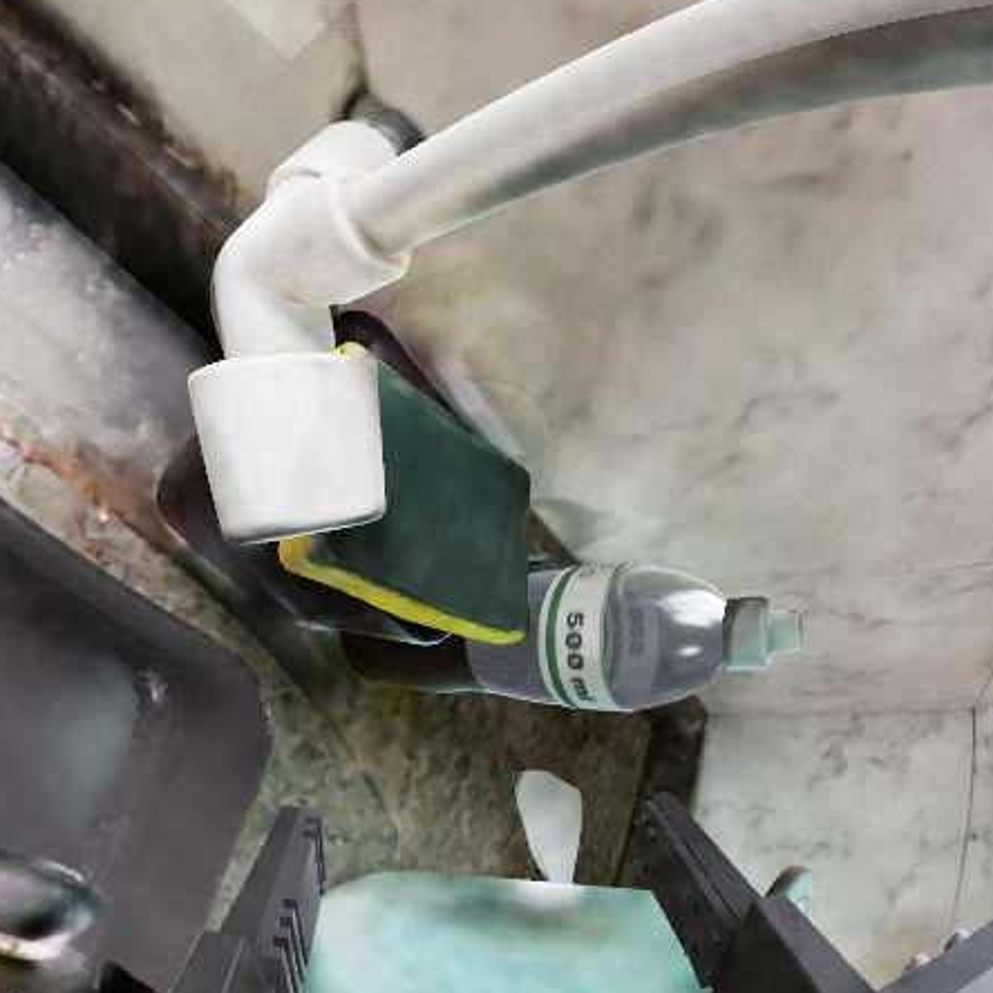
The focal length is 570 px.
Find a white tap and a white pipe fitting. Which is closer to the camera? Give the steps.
White tap: at (763, 72), depth ≈ 4.4 cm
White pipe fitting: at (282, 419), depth ≈ 11.4 cm
Compare the depths: 4.4 < 11.4
Closer: white tap
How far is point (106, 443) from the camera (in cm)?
24.4
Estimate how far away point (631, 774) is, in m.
0.583
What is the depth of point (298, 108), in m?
0.176
